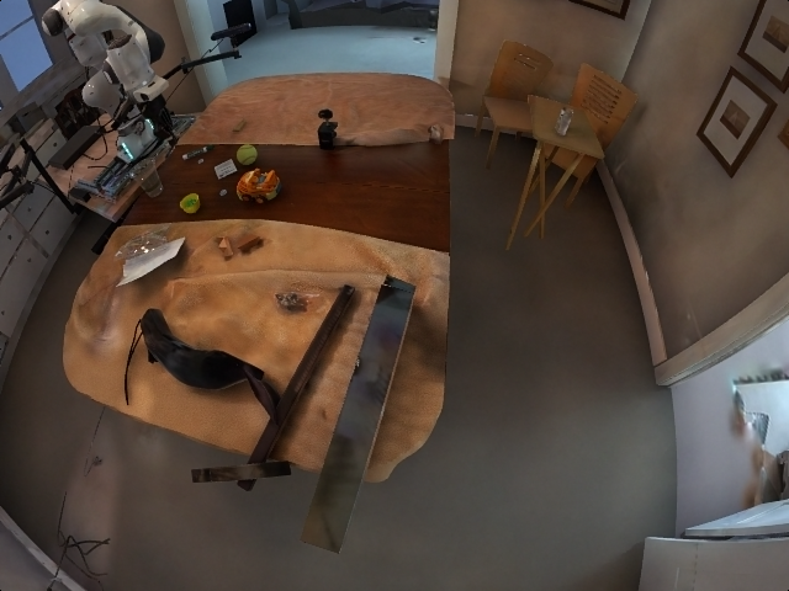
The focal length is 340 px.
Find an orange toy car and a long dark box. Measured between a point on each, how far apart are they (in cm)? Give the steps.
Orange toy car: pixel (265, 188), depth ≈ 80.7 cm
Long dark box: pixel (333, 515), depth ≈ 42.1 cm
Difference across the image ≈ 64.7 cm
Depth difference = 80.7 − 42.1 = 38.6 cm
Straight-line distance = √(difference across the image² + depth difference²) = √(64.7² + 38.6²) = 75.3 cm
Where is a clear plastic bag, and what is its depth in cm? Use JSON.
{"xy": [132, 249], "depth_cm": 69.1}
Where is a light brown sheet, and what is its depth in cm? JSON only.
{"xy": [291, 99], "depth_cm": 113.1}
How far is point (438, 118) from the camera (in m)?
1.05
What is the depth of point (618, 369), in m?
1.37
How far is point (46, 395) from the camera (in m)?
1.18
